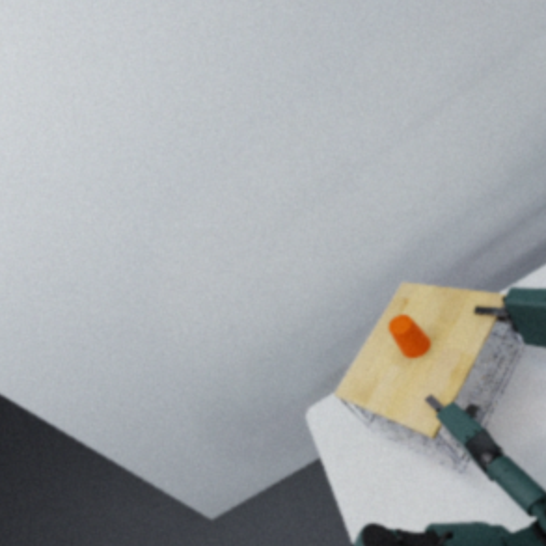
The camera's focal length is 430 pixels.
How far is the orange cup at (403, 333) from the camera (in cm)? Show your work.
Real size ≈ 10.0 cm
Opposite edges: (391, 321), (423, 353)
Apparent size = √((423 − 391)² + (353 − 321)²) = 45 px
Depth = focal length × real size / apparent size = 430 × 10.0 / 45 = 95.6 cm
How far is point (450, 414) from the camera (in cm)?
77.9
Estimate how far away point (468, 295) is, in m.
1.003
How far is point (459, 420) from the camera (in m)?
0.761
